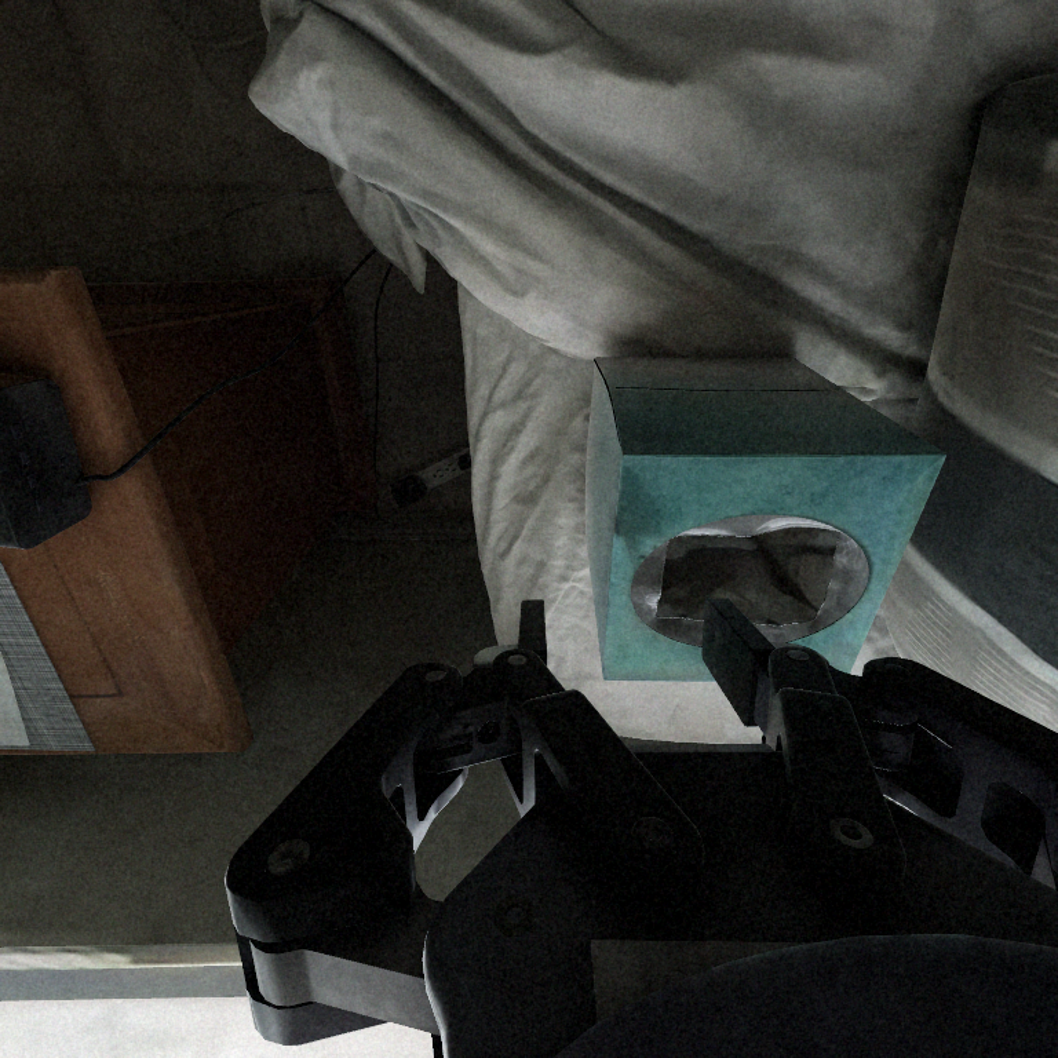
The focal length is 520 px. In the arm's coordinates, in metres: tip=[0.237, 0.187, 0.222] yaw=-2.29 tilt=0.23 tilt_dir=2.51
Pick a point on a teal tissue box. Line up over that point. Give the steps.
Teal tissue box: at (743, 453)
Spot straight below the gripper: (572, 439)
Offset right in the picture ≈ 0.043 m
Offset up in the picture ≈ 0.046 m (as if seen from straight overhead; perspective puts the point's pixel below the landing spot)
Picture right, in the arm's axes = (cos(yaw), sin(yaw)) = (cos(-2.29), sin(-2.29)) = (-0.659, -0.752)
Picture up, in the arm's axes = (-sin(yaw), cos(yaw)) = (0.752, -0.659)
Move = offset right · picture right + offset up · picture up = 0.043 · (-0.659, -0.752) + 0.046 · (0.752, -0.659) = (0.006, -0.063) m
New position = tip + move = (0.237, 0.187) + (0.006, -0.063) = (0.243, 0.124) m
Length of the move = √(0.006² + (-0.063)²) = 0.063 m
Lined up before the move (within 0.02 m)? 0.063 ≥ 0.02, so no
